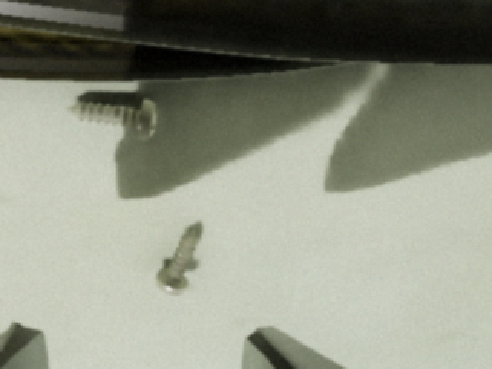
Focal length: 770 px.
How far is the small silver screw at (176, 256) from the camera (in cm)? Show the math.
Physical size ≈ 1.2 cm
Edges: (168, 293), (181, 235)
Size in pixels = √((181 − 168)² + (293 − 235)²) = 59 px
Distance from the camera = focal length × physical size / size in pixels = 770 × 1.2 / 59 = 15.7 cm
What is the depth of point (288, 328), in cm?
17.0
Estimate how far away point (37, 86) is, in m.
0.127
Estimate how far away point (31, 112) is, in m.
0.130
